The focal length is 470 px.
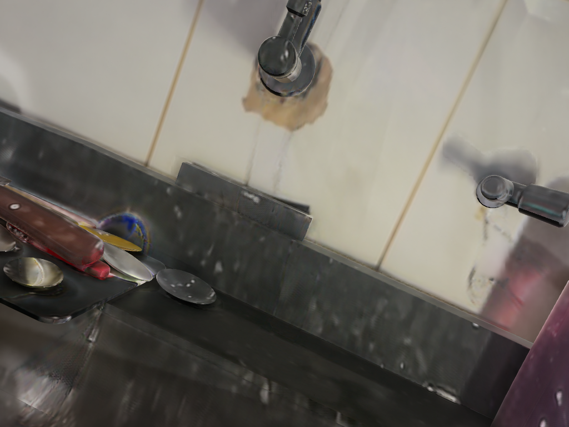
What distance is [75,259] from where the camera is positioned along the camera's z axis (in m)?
0.362

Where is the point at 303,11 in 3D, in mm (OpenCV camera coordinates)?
(13, -139, 323)

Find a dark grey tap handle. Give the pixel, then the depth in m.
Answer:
(553, 202), 0.344 m

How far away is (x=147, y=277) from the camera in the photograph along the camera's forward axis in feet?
1.319

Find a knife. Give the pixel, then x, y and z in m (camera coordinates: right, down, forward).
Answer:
(75, 250), at (-0.161, 0.029, 0.363)

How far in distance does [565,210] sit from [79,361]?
37.8cm

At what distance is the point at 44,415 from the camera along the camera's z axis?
356mm

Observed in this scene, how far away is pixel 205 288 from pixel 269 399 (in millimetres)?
121

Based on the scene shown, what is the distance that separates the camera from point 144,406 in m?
0.355

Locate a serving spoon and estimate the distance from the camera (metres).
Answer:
(125,259), 0.414 metres

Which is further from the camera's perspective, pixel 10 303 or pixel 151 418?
pixel 151 418

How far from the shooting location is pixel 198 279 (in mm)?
429

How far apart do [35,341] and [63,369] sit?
3.1 cm

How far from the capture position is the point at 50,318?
0.302m

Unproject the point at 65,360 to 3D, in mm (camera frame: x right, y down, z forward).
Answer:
(-169, 113, 362)

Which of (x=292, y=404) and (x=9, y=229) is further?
(x=9, y=229)

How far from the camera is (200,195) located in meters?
0.447

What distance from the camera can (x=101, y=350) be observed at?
0.358 m

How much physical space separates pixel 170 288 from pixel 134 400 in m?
0.093

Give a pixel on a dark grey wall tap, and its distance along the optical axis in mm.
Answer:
(498, 191), 350 mm

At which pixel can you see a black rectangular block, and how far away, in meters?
(287, 221), 0.435 meters

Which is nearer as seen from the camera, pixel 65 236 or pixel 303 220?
pixel 65 236
